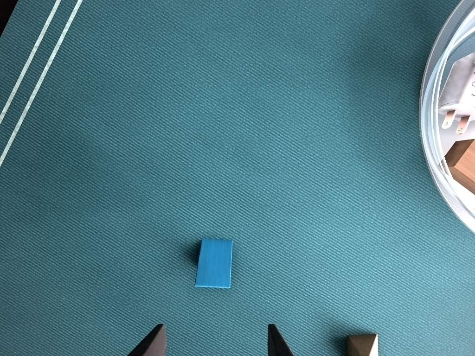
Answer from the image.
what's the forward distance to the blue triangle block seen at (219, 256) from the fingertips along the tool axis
About 2.9 in.

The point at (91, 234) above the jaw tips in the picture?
Yes.

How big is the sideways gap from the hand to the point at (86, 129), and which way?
Left 4.8 in.

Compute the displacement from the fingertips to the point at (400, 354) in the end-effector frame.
Right 6.3 in, then down 4.2 in, then forward 2.7 in.

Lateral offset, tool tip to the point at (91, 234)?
Left 4.7 in.

